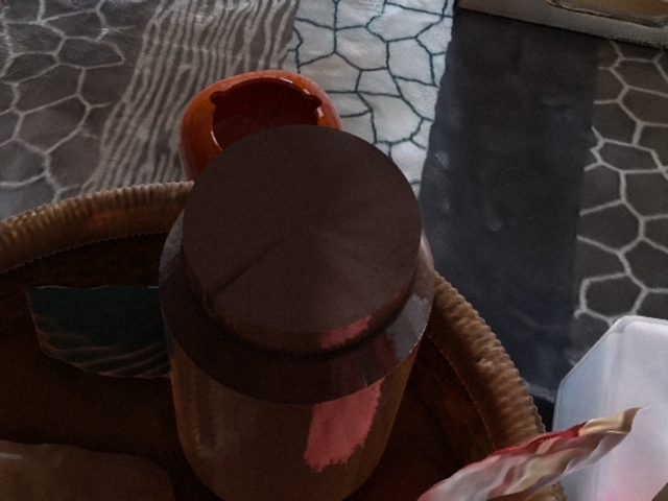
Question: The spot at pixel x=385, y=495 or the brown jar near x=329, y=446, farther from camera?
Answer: The spot at pixel x=385, y=495.

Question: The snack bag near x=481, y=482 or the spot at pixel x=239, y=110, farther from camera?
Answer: The spot at pixel x=239, y=110.

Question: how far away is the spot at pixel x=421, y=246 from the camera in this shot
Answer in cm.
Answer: Approximately 46.5 cm.

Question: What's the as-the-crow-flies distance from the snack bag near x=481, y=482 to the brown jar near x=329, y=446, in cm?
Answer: Approximately 8.1 cm.

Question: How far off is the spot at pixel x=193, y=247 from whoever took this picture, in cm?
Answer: Approximately 42.9 cm.

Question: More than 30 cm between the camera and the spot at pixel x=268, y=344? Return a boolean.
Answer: True

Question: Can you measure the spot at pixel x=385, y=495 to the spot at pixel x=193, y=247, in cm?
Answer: Approximately 21.9 cm.

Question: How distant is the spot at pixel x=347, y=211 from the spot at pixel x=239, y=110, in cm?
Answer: Approximately 26.6 cm.

